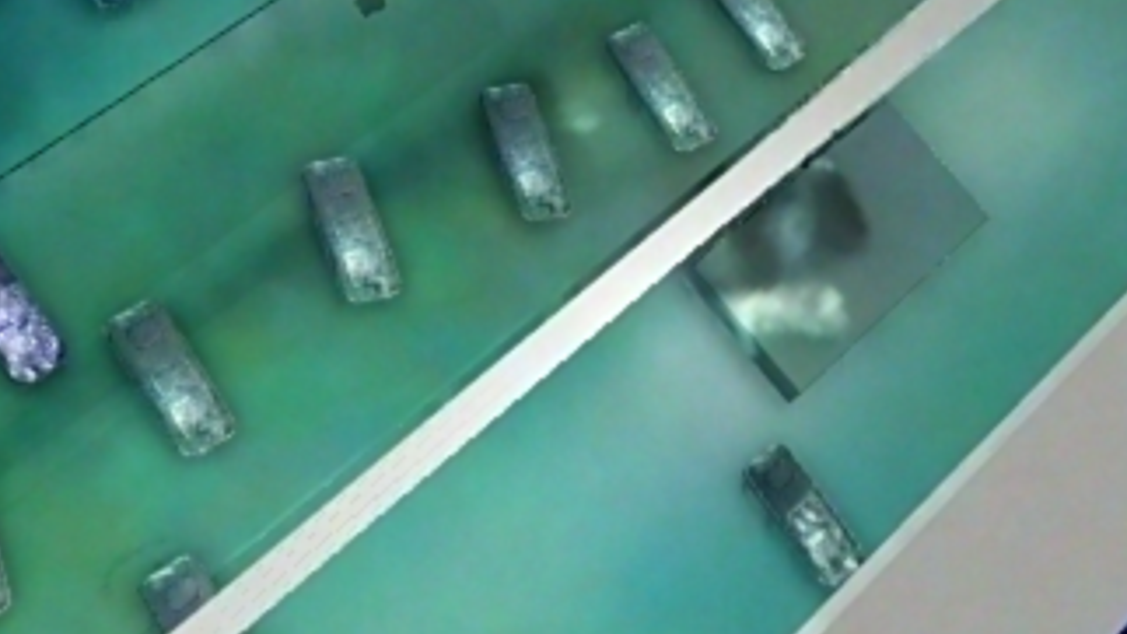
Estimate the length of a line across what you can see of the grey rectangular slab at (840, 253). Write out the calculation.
Real size ≈ 13.2 cm
Opposite edges: (784, 188), (890, 311)
Size in pixels = √((890 - 784)² + (311 - 188)²) = 162 px
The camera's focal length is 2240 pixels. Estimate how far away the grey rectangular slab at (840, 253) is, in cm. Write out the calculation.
Depth = focal length × real size / size in pixels = 2240 × 13.2 / 162 = 182.5 cm
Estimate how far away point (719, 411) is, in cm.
176.1
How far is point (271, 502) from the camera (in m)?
1.584
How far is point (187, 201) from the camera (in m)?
1.655
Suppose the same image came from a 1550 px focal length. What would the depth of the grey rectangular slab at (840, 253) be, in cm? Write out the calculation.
Depth = focal length × real size / size in pixels = 1550 × 13.2 / 162 = 126.3 cm
